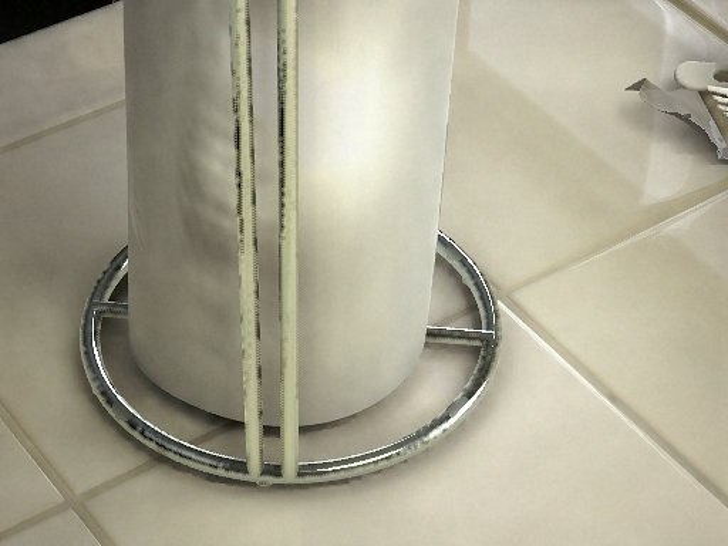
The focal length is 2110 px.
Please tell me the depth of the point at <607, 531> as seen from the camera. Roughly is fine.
The point at <607, 531> is at a depth of 23 in.

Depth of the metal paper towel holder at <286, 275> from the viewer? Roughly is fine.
The camera sees the metal paper towel holder at <286, 275> at a depth of 21 in.

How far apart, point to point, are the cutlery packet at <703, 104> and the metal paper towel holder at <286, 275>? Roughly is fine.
Measured point to point, the cutlery packet at <703, 104> and the metal paper towel holder at <286, 275> are 10 in apart.

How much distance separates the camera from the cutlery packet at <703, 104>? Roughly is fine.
The cutlery packet at <703, 104> appears at a camera distance of 29 in.

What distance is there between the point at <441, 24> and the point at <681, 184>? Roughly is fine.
The point at <441, 24> and the point at <681, 184> sit about 8 in from each other.

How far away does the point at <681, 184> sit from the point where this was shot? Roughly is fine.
Along the camera's viewing axis, the point at <681, 184> is 28 in out.

